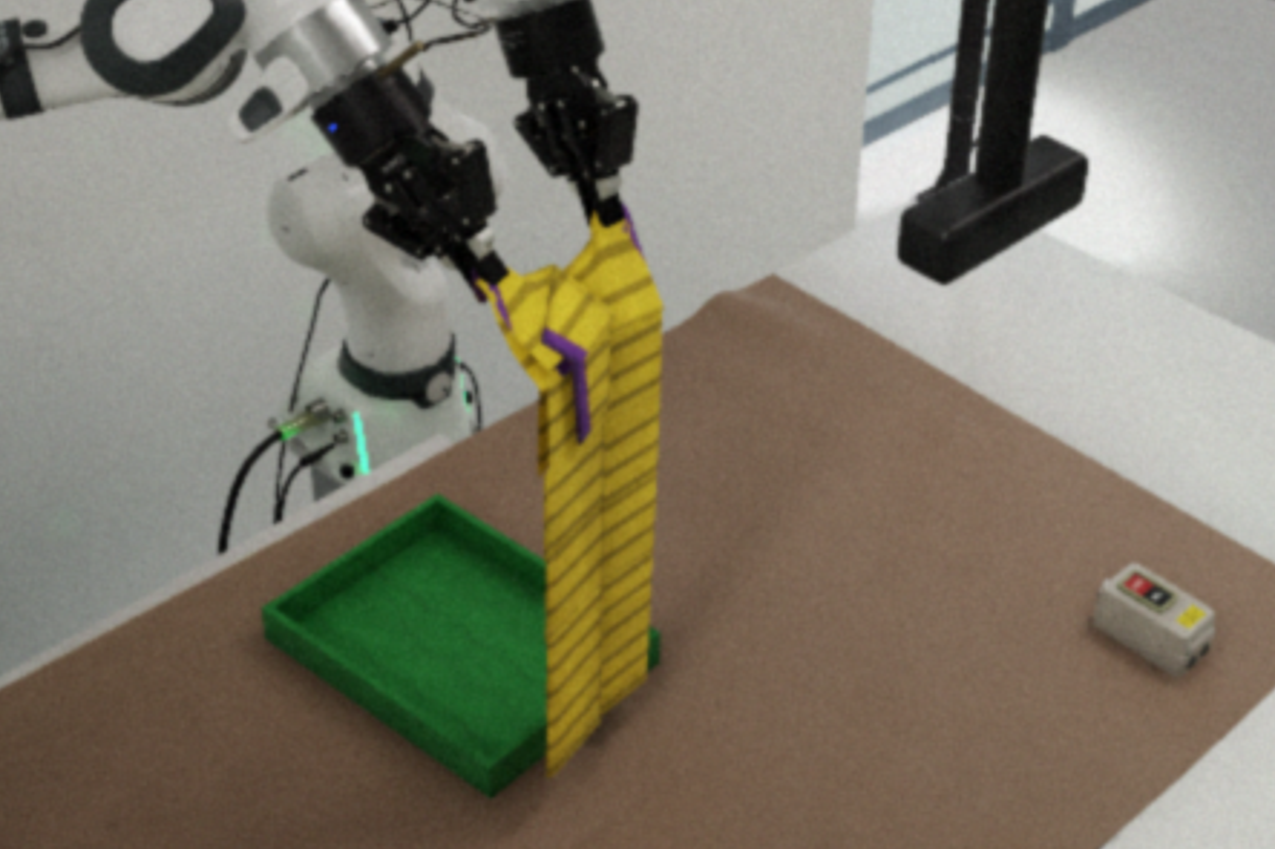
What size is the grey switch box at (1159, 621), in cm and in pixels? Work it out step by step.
Physical size ≈ 11.7 cm
Endpoints: (1102, 585), (1208, 652)
Size in pixels = √((1208 − 1102)² + (652 − 585)²) = 125 px
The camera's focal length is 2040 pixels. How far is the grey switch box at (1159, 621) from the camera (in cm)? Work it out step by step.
Distance = focal length × physical size / size in pixels = 2040 × 11.7 / 125 = 190.9 cm
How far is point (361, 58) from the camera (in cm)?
143.2
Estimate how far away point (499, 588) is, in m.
1.952
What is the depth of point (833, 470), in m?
2.139
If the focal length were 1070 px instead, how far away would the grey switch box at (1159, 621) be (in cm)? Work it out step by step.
Distance = focal length × physical size / size in pixels = 1070 × 11.7 / 125 = 100.2 cm
